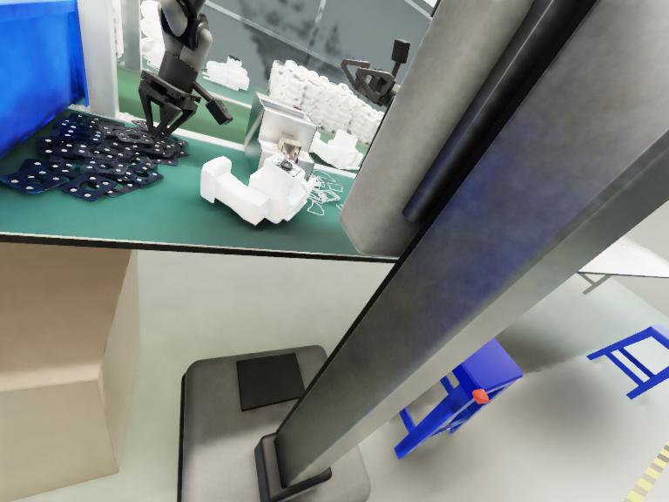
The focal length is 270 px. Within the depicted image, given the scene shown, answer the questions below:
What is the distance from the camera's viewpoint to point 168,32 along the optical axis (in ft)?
1.428

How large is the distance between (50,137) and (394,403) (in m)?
0.700

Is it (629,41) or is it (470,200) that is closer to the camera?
(629,41)

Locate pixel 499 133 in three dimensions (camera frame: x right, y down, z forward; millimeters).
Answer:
(143, -102, 232)

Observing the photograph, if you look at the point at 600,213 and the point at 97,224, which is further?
the point at 97,224

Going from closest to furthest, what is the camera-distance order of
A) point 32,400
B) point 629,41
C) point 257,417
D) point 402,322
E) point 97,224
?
point 629,41, point 402,322, point 97,224, point 32,400, point 257,417

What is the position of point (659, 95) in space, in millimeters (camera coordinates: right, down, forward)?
(187, -89, 154)

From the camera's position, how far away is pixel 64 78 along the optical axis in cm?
51.1

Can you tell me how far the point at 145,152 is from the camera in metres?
0.521

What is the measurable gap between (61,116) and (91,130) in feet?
0.294

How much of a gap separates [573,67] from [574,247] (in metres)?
0.130

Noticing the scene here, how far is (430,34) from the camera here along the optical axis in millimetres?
260

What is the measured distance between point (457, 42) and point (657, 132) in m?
0.159

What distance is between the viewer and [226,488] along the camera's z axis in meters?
0.621

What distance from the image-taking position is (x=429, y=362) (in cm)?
29.1

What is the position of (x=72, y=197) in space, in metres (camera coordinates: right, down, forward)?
(-0.371, -0.076, 0.378)

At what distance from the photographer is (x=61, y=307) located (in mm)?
472

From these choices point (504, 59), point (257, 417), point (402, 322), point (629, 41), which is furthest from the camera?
point (257, 417)

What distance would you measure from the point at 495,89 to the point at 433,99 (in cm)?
5.0

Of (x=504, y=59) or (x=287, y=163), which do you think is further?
(x=287, y=163)

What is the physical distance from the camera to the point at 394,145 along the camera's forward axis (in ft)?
0.968

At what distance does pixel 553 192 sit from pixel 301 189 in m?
0.392

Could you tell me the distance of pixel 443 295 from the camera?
26.8cm
